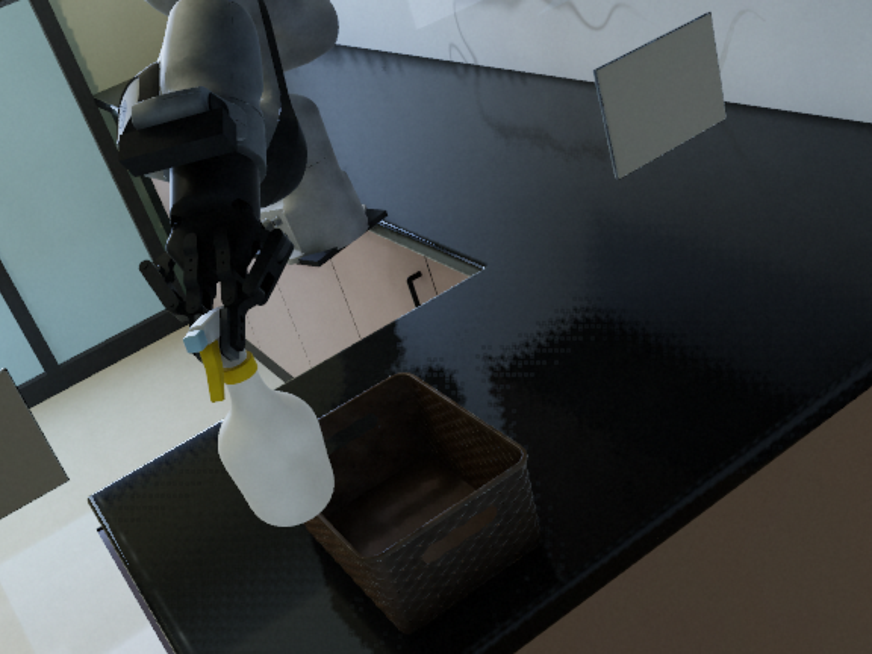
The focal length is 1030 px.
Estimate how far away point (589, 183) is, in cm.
161.8
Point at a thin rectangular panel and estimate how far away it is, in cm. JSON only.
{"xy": [682, 73], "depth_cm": 81.4}
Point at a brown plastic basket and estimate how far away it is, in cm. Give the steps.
Location: (418, 509)
Edges: (328, 552), (501, 432)
Apparent size = √((501 - 328)² + (552 - 432)²) = 211 px
Actual size ≈ 20.3 cm
Distance = focal length × actual size / apparent size = 1030 × 20.3 / 211 = 99.1 cm
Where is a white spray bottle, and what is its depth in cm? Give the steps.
Location: (279, 468)
Edges: (227, 470), (320, 428)
Apparent size = √((320 - 227)² + (470 - 428)²) = 102 px
Actual size ≈ 8.4 cm
Distance = focal length × actual size / apparent size = 1030 × 8.4 / 102 = 84.8 cm
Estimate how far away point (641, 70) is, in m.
0.792
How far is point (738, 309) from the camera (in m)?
1.198
